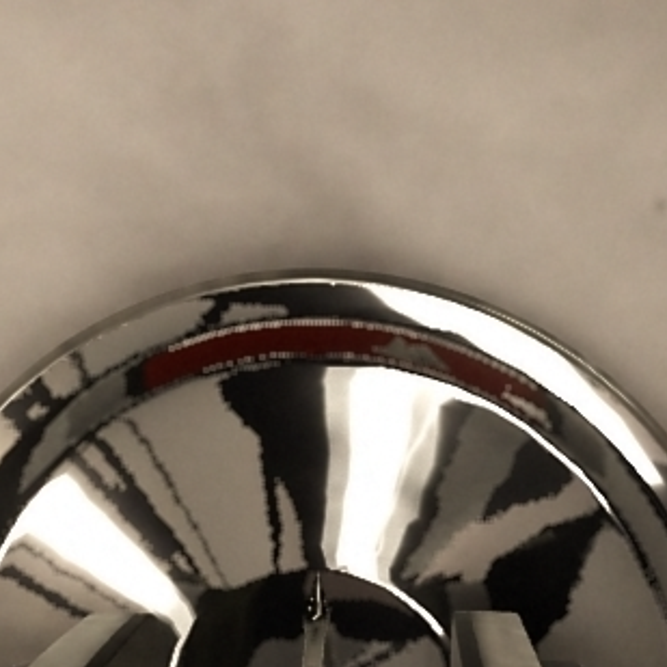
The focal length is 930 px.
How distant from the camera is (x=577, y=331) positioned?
3.96 inches

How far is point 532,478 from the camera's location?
99 mm

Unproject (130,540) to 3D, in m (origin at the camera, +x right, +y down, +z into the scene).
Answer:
(-0.022, 0.023, 0.102)

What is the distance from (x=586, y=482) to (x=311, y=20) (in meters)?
0.058

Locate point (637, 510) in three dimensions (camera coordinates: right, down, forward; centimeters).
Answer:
(3.3, 1.9, 9.7)

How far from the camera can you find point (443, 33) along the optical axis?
0.102m

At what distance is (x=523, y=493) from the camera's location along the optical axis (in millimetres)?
99

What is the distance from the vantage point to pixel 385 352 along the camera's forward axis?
10.0 cm

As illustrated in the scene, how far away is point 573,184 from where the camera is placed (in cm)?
10.1

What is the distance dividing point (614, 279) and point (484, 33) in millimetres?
29

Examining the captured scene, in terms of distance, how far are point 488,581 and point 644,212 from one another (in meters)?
0.043

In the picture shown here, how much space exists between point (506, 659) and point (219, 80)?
0.067m

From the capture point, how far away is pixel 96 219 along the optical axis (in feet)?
0.347

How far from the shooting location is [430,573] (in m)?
0.098

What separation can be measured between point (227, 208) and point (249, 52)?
0.016m

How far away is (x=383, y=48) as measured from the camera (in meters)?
0.103

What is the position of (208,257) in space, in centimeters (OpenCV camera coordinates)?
(-1.3, -0.8, 10.5)
